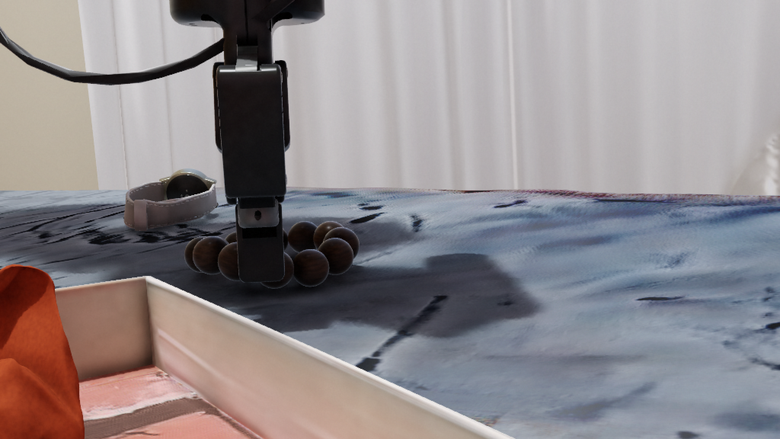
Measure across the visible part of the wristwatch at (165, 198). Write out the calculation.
True size ≈ 7.3 cm
Edge pixels: (124, 208), (215, 188)
Size in the image = √((215 - 124)² + (208 - 188)²) = 93 px
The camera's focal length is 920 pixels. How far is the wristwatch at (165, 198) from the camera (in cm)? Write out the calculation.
Distance = focal length × true size / size in the image = 920 × 7.3 / 93 = 72.2 cm
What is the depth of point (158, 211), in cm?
67.7
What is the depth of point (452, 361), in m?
0.359
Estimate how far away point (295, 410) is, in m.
0.251
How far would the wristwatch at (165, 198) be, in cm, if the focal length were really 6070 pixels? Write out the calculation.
Distance = focal length × true size / size in the image = 6070 × 7.3 / 93 = 476.5 cm
